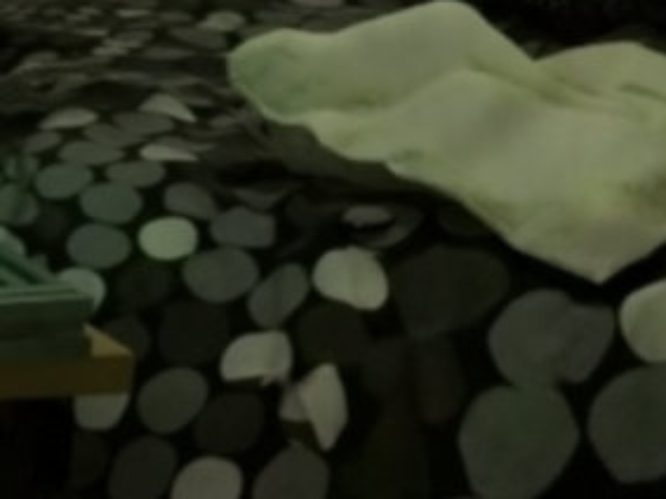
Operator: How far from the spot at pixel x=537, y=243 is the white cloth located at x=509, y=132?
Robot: That's roughly 10 centimeters.
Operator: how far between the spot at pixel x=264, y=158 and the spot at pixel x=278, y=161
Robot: approx 1 centimeter
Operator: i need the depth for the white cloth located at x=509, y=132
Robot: It's about 415 centimeters away.
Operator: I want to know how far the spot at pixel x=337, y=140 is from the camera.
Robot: The spot at pixel x=337, y=140 sits about 419 centimeters away.
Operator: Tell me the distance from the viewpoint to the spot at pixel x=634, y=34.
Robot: The camera is 471 centimeters from the spot at pixel x=634, y=34.
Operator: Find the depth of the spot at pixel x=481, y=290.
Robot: About 409 centimeters from the camera.
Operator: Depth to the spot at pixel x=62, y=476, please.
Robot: Close to 373 centimeters.
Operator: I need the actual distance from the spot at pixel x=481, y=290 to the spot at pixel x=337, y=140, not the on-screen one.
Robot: It comes to 17 centimeters.
